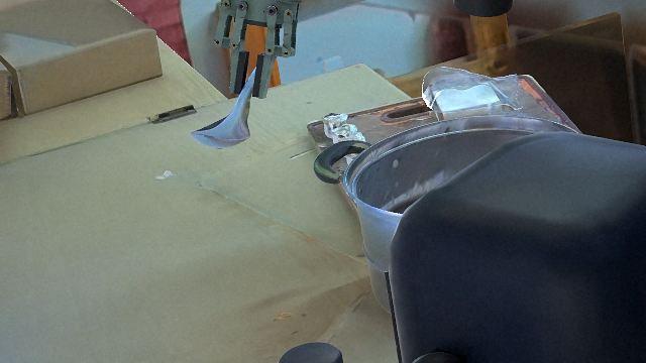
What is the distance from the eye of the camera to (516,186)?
190.3cm

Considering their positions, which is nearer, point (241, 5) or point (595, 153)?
point (595, 153)

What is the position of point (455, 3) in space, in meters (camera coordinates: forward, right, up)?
(2.471, 0.145, 0.194)

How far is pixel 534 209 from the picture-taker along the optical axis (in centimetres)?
185.5

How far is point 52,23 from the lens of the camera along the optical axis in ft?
10.72

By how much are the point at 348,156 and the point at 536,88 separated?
0.30 metres

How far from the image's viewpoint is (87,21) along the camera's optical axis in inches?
127.97

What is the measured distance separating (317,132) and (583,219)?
1077 mm

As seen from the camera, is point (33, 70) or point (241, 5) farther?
point (33, 70)

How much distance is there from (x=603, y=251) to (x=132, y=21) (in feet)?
5.02

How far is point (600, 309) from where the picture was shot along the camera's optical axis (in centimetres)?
179.1

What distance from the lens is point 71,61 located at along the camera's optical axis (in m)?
3.13

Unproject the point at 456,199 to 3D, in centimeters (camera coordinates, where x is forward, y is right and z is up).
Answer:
(190.0, 11.2, -1.5)

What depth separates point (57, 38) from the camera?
3201mm

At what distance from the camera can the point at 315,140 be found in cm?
285.2

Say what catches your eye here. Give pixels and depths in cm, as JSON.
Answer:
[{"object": "dumpling", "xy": [329, 124], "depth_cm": 284.3}, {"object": "light blue spoon", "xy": [234, 135], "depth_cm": 256.9}]

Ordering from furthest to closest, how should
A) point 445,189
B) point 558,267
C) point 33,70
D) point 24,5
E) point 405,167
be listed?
1. point 24,5
2. point 33,70
3. point 405,167
4. point 445,189
5. point 558,267

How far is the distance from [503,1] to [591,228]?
678 millimetres
